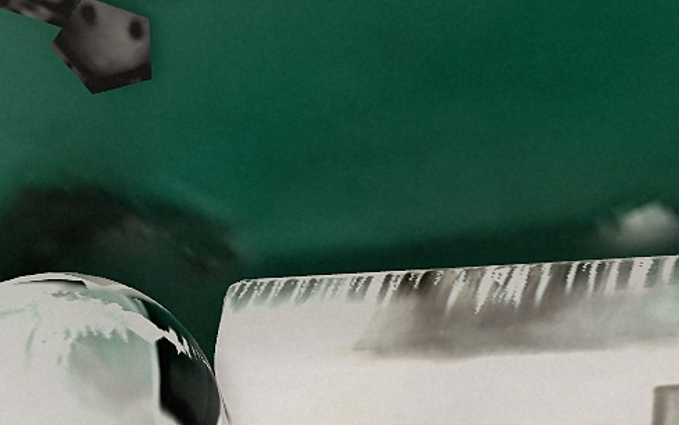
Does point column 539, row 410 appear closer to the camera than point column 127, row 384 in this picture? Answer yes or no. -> No.
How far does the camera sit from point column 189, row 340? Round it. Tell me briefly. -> Maybe 6 in.
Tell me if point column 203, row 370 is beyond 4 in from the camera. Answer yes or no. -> Yes.
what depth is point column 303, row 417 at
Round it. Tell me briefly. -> Roughly 7 in from the viewpoint.
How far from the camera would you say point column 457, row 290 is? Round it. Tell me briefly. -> Around 7 in.
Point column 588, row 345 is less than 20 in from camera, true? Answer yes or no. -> Yes.
